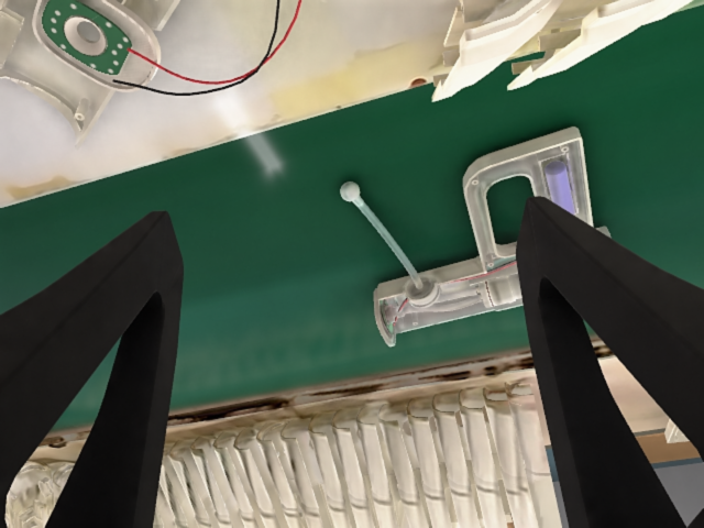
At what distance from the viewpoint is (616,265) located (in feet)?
0.26

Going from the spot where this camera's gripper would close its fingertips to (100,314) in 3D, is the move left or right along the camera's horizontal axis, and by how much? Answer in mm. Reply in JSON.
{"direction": "left", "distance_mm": 32}

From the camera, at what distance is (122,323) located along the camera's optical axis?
8.8 cm

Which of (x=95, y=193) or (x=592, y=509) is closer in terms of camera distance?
(x=592, y=509)

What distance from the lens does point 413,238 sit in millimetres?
527

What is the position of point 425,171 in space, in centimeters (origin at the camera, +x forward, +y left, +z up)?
(46.0, -5.4, 6.8)

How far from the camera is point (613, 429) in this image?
0.10 m

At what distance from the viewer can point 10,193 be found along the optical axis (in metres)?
0.42

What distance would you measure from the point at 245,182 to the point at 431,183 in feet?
0.46

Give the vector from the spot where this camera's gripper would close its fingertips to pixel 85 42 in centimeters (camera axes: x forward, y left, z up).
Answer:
(18.3, 12.6, 9.9)

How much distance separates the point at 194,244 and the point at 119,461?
0.44 metres

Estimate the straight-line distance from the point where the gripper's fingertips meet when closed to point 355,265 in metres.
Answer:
0.44

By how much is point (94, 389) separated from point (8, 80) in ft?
1.63

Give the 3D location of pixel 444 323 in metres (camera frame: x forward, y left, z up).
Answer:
(0.654, -0.097, -0.063)

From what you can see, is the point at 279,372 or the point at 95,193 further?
the point at 279,372

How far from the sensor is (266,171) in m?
0.45

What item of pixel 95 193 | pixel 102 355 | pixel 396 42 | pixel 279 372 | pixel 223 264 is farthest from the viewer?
pixel 279 372

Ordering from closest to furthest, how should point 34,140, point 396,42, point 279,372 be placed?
point 396,42
point 34,140
point 279,372

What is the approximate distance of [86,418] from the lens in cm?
82.6

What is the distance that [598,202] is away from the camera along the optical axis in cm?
49.9

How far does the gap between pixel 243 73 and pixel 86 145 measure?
4.56 inches

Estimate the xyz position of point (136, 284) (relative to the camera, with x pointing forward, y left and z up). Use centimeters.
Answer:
(9.3, 3.2, -0.3)

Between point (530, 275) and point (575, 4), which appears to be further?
point (575, 4)

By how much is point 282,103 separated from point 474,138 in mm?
144

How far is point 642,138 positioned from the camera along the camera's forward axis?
0.44m

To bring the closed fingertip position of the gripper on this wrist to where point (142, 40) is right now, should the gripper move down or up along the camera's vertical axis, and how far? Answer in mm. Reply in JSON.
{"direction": "up", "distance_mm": 99}

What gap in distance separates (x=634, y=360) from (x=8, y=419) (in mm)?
68
